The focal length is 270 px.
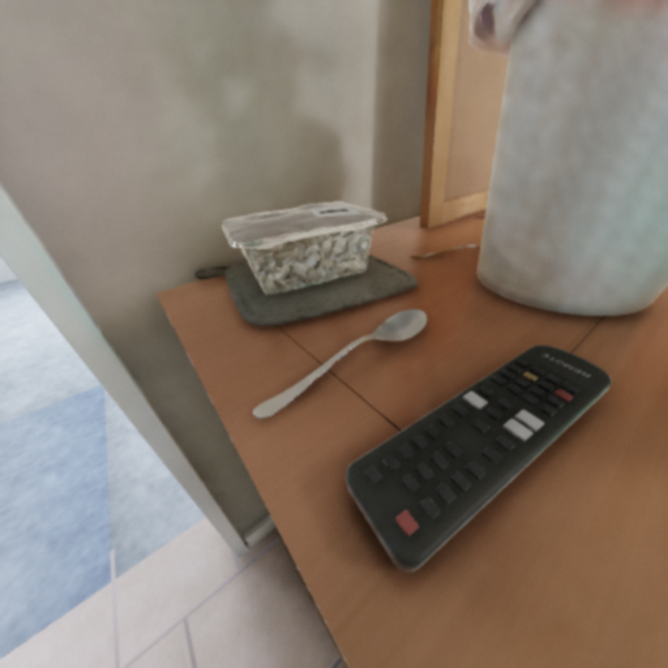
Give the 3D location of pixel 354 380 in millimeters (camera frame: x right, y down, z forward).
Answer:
(15, 35, 201)

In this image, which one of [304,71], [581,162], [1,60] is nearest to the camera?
[581,162]

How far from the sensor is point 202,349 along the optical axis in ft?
0.81

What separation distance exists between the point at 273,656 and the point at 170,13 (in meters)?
1.20

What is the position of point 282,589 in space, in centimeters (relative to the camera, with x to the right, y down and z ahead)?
(-14.6, 72.3, 75.5)

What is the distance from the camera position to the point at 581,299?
9.38 inches

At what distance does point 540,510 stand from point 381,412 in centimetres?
8.8

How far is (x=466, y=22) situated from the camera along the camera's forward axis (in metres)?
0.41

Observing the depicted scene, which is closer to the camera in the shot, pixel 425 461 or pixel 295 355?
pixel 425 461

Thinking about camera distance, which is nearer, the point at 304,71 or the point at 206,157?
the point at 206,157

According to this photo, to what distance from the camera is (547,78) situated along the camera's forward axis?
0.19 m

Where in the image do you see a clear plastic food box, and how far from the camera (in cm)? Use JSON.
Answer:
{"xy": [349, 239], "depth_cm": 30.7}

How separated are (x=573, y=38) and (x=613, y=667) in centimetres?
31.6

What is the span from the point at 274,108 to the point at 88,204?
0.27 metres

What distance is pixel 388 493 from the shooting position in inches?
4.50

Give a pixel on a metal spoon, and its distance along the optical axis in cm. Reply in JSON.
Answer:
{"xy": [398, 333], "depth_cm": 24.4}

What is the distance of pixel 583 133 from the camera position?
0.18 metres

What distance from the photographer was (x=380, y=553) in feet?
0.38

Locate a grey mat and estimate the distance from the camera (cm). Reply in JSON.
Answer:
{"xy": [388, 282], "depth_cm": 31.7}

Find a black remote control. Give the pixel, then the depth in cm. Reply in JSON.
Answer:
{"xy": [425, 505], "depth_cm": 10.8}

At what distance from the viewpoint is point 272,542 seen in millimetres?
846
